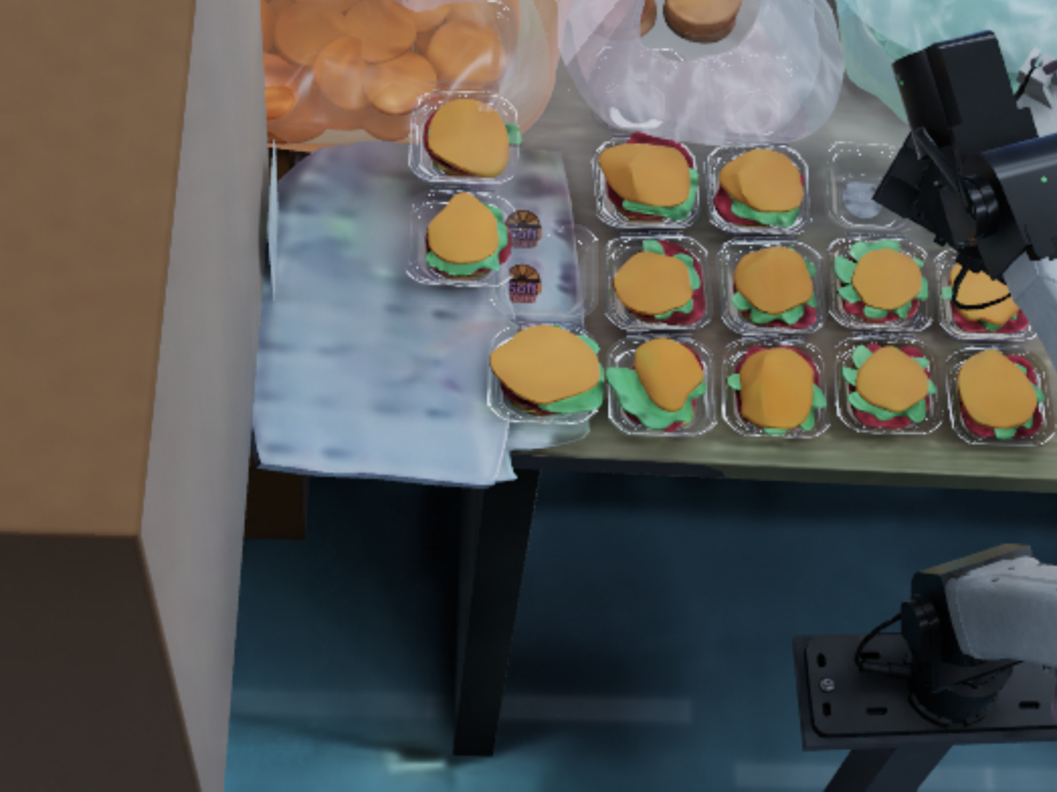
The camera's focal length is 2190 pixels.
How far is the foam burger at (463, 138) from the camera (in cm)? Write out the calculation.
Real size ≈ 7.0 cm
Edges: (428, 118), (507, 164)
Size in pixels = √((507 - 428)² + (164 - 118)²) = 91 px
Depth = focal length · real size / size in pixels = 2190 · 7.0 / 91 = 168.5 cm
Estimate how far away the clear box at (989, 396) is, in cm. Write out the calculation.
Real size ≈ 7.9 cm
Edges: (948, 396), (1050, 396)
Size in pixels = 1050 - 948 = 102 px
Depth = focal length · real size / size in pixels = 2190 · 7.9 / 102 = 169.6 cm
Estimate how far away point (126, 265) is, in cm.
93.5
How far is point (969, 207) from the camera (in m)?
1.174
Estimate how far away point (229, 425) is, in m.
1.322
